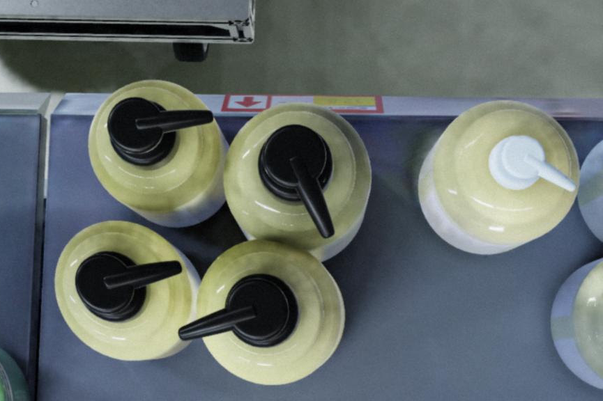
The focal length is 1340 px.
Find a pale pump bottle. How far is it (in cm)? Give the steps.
Position in the image: (486, 168)
Edge pixels: (464, 112), (529, 241)
Apparent size = √((529 - 464)² + (241 - 112)²) = 144 px
Physical size ≈ 8.2 cm
Distance from the camera = focal length · physical size / apparent size = 1340 · 8.2 / 144 = 76.3 cm
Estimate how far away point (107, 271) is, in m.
0.69
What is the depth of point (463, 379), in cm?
85.3
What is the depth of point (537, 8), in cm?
216.6
